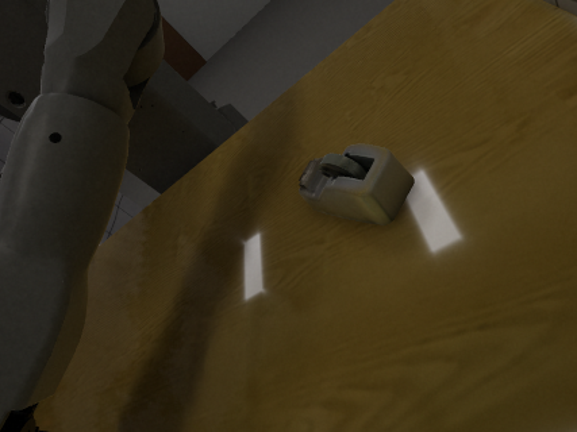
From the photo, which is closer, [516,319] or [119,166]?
[516,319]

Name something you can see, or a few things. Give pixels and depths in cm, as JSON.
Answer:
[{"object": "grey tape dispenser", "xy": [345, 191], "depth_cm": 36.5}]

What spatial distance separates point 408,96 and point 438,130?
3.13 inches

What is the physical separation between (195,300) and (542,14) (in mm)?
479

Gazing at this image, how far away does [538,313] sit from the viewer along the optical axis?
258mm

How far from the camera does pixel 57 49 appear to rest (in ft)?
1.272

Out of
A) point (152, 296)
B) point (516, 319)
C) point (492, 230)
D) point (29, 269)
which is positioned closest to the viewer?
point (516, 319)

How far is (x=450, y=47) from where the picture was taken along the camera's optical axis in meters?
0.465

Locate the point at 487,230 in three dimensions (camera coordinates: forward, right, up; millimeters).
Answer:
(311, 147, -11)

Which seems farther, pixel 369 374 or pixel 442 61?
pixel 442 61

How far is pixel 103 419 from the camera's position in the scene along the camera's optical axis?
1.622ft

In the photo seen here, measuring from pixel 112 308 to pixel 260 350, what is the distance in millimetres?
370

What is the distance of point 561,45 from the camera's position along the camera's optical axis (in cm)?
36.6

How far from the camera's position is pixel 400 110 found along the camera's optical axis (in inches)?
18.10

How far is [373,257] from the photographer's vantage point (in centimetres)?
36.6

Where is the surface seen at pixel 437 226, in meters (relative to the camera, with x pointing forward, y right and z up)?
(0.342, 0.121, -0.008)

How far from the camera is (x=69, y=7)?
39.3 cm

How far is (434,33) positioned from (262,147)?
274 millimetres
